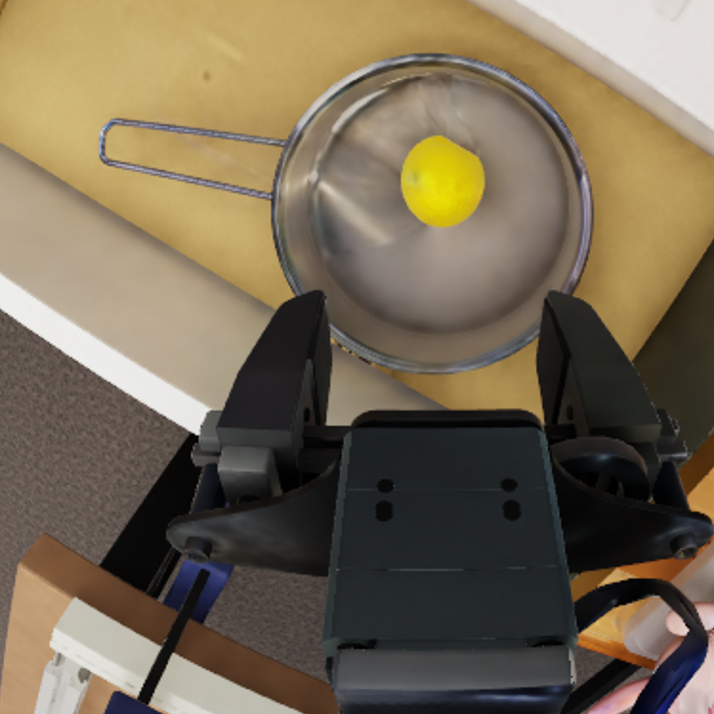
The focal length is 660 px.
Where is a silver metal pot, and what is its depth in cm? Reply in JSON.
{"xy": [443, 327], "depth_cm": 25.6}
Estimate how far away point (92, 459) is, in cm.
86.2
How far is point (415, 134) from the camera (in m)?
0.241
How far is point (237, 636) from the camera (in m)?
0.964
